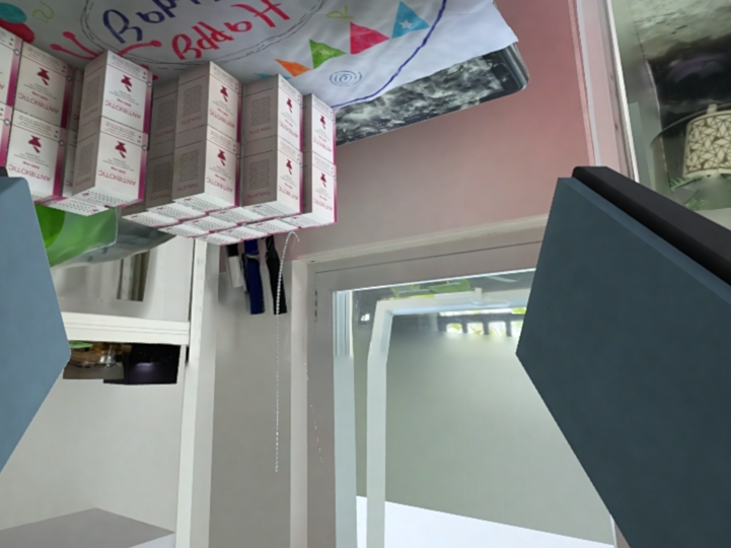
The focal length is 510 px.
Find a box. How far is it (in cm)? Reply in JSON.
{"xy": [118, 96], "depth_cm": 66.8}
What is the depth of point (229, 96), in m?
0.72
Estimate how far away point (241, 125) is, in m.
0.73
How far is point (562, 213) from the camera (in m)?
0.06
